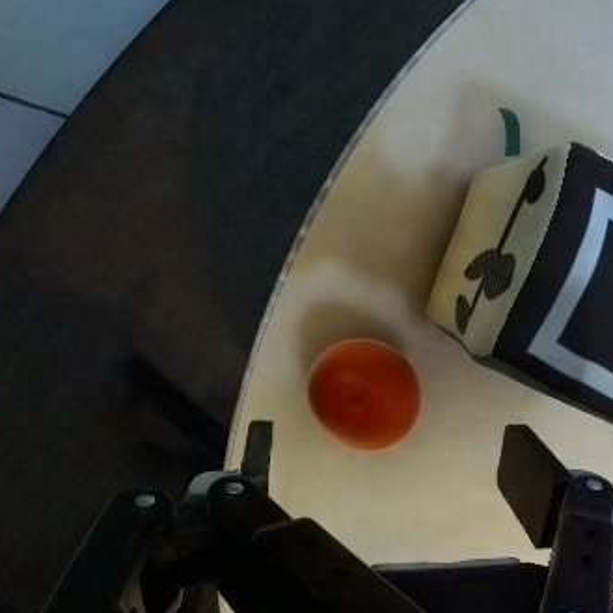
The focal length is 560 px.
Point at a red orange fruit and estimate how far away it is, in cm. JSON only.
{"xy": [367, 399], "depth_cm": 19.9}
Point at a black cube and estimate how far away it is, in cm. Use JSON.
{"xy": [543, 267], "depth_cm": 15.2}
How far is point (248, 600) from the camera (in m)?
0.116
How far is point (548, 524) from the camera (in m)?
0.133
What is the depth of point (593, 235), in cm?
14.9
